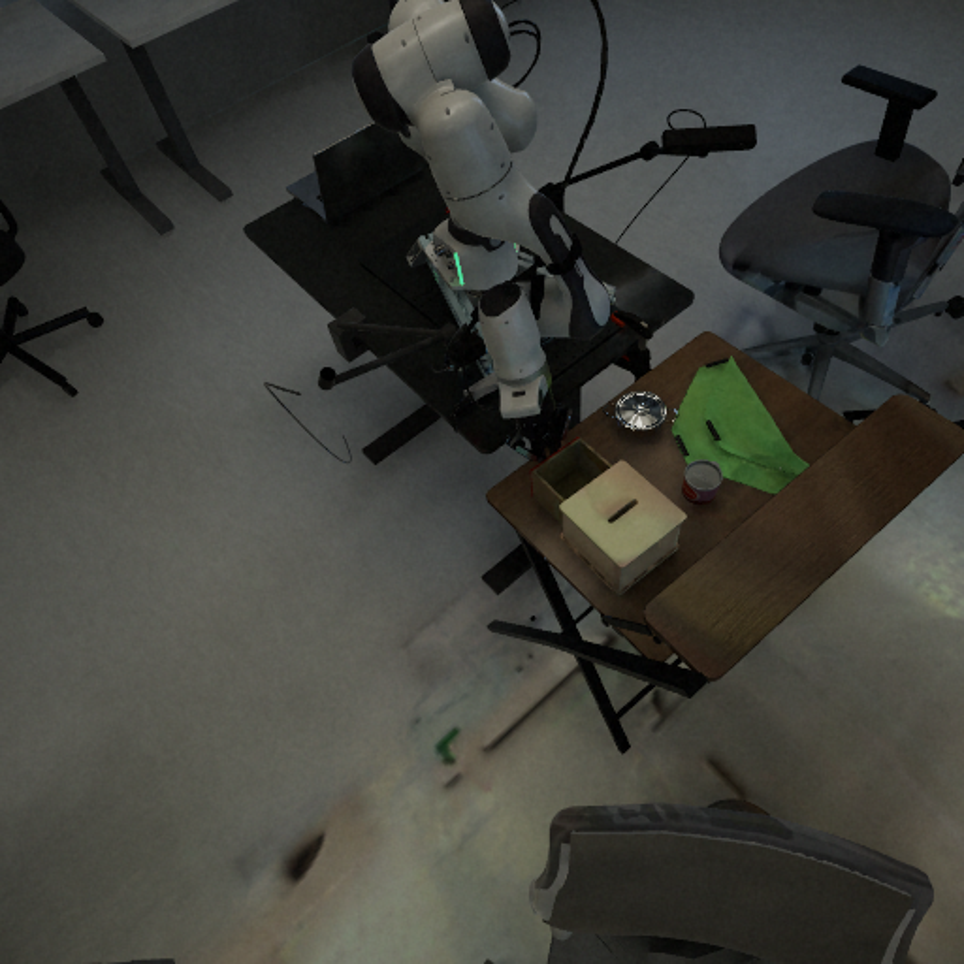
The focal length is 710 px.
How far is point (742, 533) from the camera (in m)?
1.110
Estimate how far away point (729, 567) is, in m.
1.080
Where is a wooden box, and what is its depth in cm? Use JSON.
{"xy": [637, 533], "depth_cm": 115.3}
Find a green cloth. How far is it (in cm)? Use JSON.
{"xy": [708, 418], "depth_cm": 139.2}
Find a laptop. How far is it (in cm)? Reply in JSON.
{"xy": [354, 170], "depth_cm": 172.2}
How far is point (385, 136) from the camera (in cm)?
170.3
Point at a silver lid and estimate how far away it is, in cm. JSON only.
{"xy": [644, 407], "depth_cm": 137.3}
